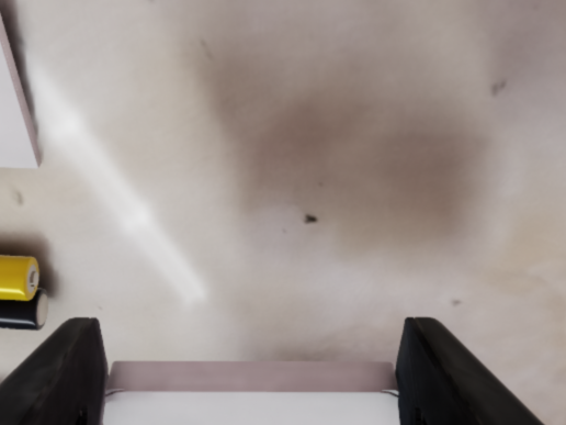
Relative to the camera, the point at 144,271 sits at a depth of 153 mm.
The segment joining the point at 66,182 and the point at 12,143 has a length of 15 mm.
Looking through the camera, the point at 395,87 is about 123 mm away.
The z-distance from the camera to the point at 524,181 is 138 mm.
From where the picture was taken, the point at 66,182 is about 136 mm away.
In camera coordinates, the point at 12,143 has a depth of 126 mm.
